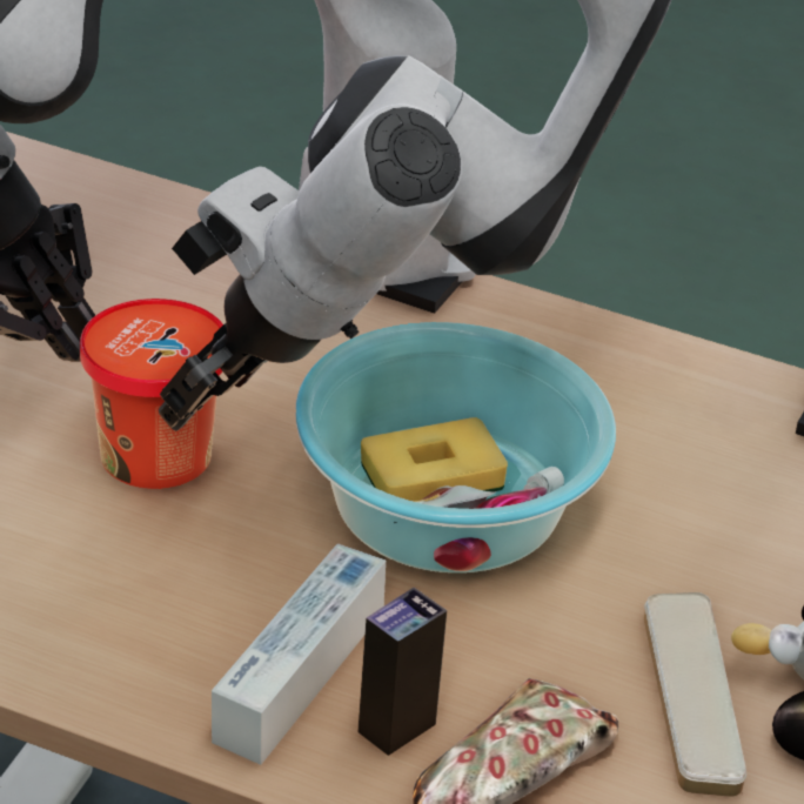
I'm curious how wide the flat case at 705,724 is. Report lengths in meters.
0.05
I want to know how far the flat case at 705,724 is from the camera. Report lengths in meters.
1.65
